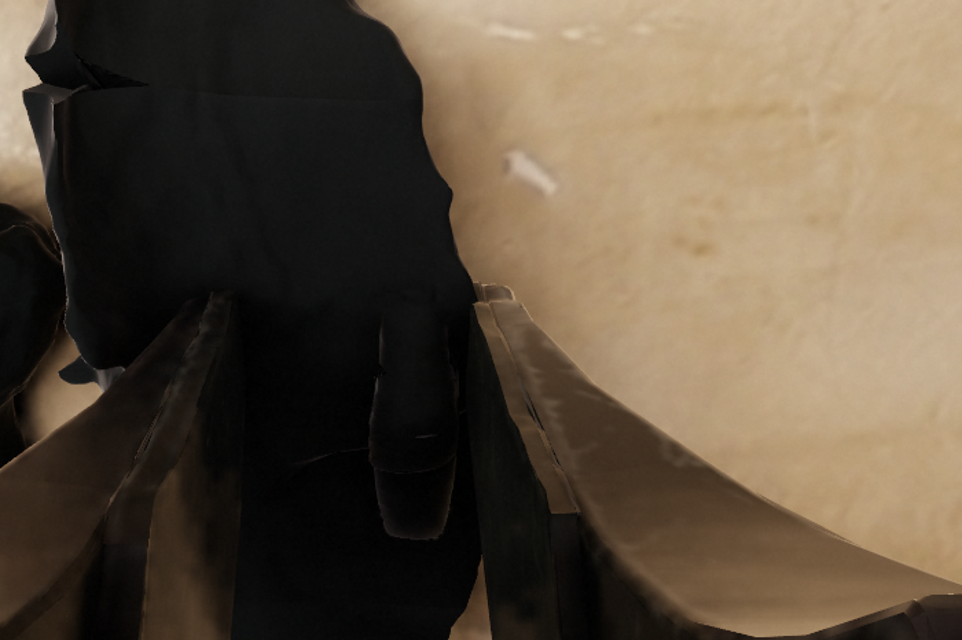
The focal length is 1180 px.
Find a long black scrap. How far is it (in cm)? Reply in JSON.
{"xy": [297, 179], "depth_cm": 13.8}
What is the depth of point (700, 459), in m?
0.095
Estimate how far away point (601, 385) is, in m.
0.165
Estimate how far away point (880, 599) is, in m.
0.063
